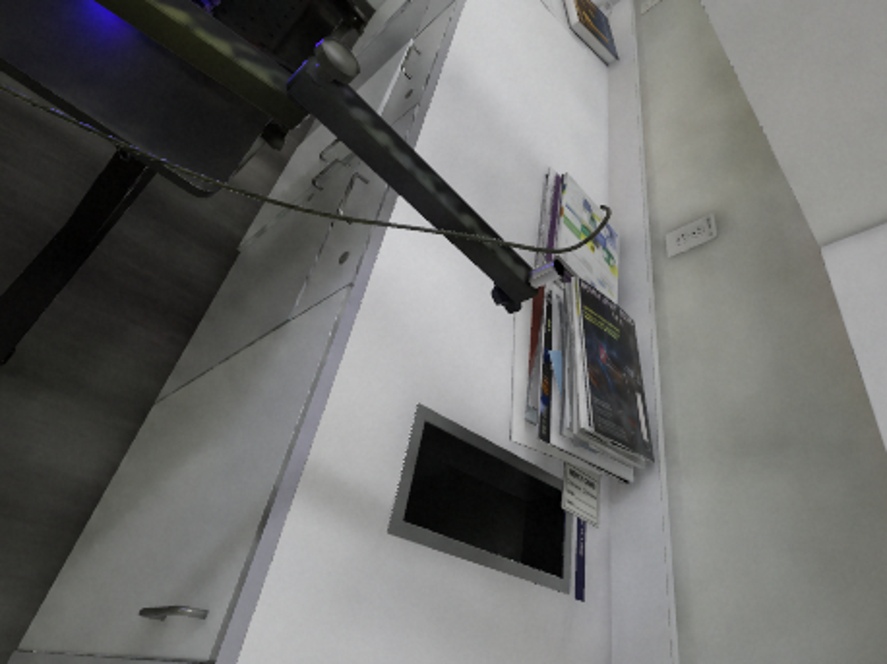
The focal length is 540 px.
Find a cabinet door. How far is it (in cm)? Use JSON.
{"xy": [130, 599], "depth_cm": 67.2}
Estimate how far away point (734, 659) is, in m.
0.748
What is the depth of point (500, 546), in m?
1.000
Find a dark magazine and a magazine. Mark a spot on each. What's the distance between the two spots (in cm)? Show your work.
Dark magazine: pixel (614, 359), depth ~ 94.0 cm
Magazine: pixel (543, 393), depth ~ 85.5 cm
Gap across the image ~ 13.6 cm
Depth gap = 94.0 - 85.5 = 8.5 cm
Straight-line distance = sqrt(gap across the image**2 + depth gap**2) = sqrt(13.6**2 + 8.5**2) = 16.0 cm
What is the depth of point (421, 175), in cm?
40.2
